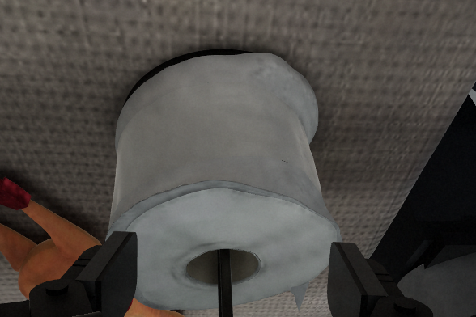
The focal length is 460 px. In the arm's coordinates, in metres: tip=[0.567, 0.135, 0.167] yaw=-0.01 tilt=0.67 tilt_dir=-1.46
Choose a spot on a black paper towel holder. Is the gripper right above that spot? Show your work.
Black paper towel holder: pixel (224, 289)
Where the gripper would land: (217, 15)
Error right in the picture ≈ -0.001 m
Error up in the picture ≈ -0.070 m
Picture right, in the arm's axes = (cos(yaw), sin(yaw)) = (cos(-0.01), sin(-0.01)) = (1.000, -0.010)
Picture up, in the arm's axes = (-sin(yaw), cos(yaw)) = (0.010, 1.000)
Move = error right × picture right + error up × picture up = -0.001 × (1.000, -0.010) + (-0.070) × (0.010, 1.000) = (-0.002, -0.070) m
Target = tip + move = (0.567, 0.135) + (-0.002, -0.070) = (0.565, 0.065) m
Distance to move = √((-0.002)² + (-0.070)²) = 0.070 m
Lined up (within 0.02 m)? 0.070 ≥ 0.02, so no
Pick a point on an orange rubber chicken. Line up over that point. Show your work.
Orange rubber chicken: pixel (59, 248)
Where the gripper would land: (217, 15)
Error right in the picture ≈ -0.132 m
Error up in the picture ≈ -0.199 m
Picture right, in the arm's axes = (cos(yaw), sin(yaw)) = (cos(-0.01), sin(-0.01)) = (1.000, -0.010)
Picture up, in the arm's axes = (-sin(yaw), cos(yaw)) = (0.010, 1.000)
Move = error right × picture right + error up × picture up = -0.132 × (1.000, -0.010) + (-0.199) × (0.010, 1.000) = (-0.134, -0.198) m
Target = tip + move = (0.567, 0.135) + (-0.134, -0.198) = (0.433, -0.063) m
Distance to move = √((-0.134)² + (-0.198)²) = 0.239 m
Lined up before the move (within 0.02 m)? 0.239 ≥ 0.02, so no
